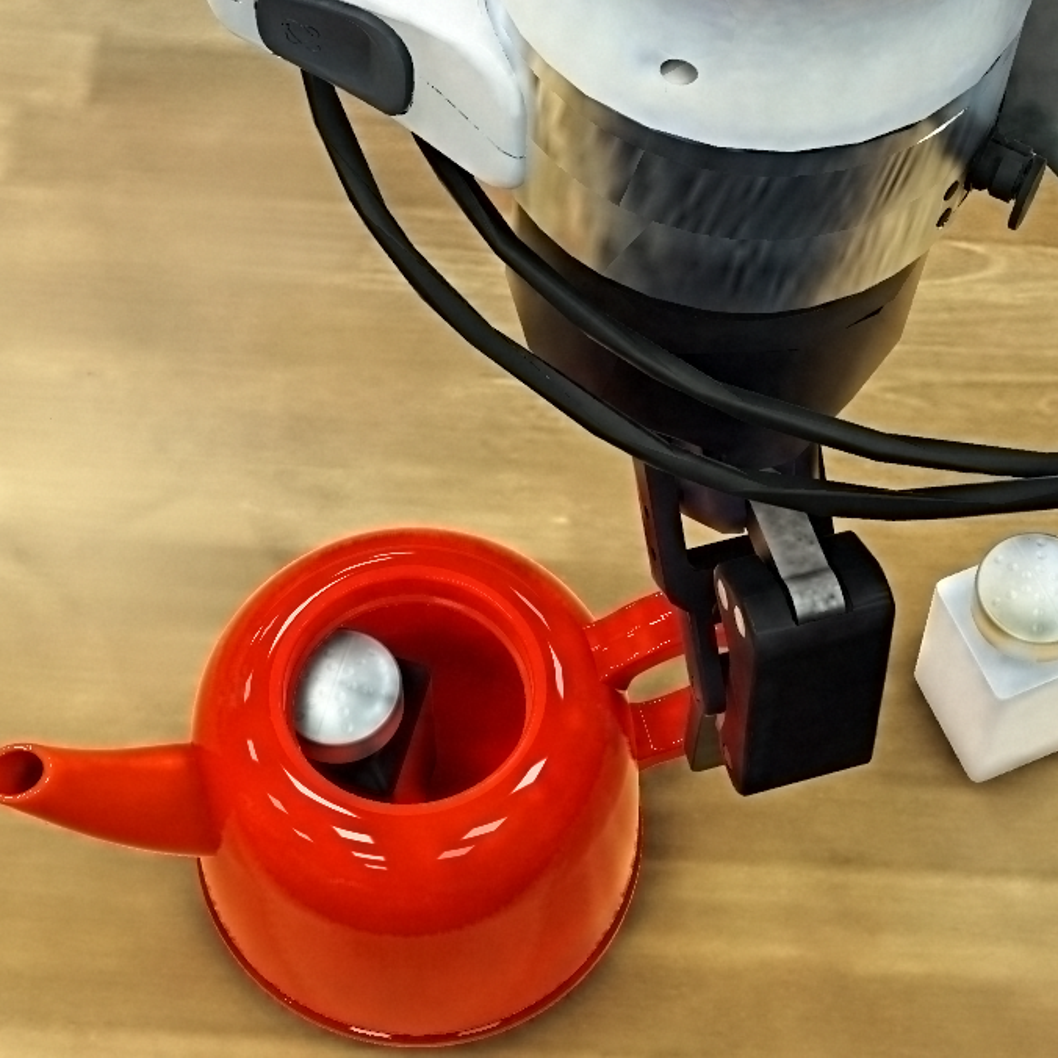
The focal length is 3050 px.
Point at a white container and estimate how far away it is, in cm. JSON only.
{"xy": [1032, 698], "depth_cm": 72.8}
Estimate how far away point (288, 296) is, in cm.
83.1
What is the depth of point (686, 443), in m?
0.564
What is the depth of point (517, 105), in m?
0.473
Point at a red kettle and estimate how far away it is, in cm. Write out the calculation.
Pixel: (546, 741)
Edge pixels: (228, 949), (510, 547)
Apparent size = √((510 - 228)² + (949 - 547)²) = 491 px
True size ≈ 11.9 cm
Distance from the camera = focal length × true size / apparent size = 3050 × 11.9 / 491 = 73.9 cm
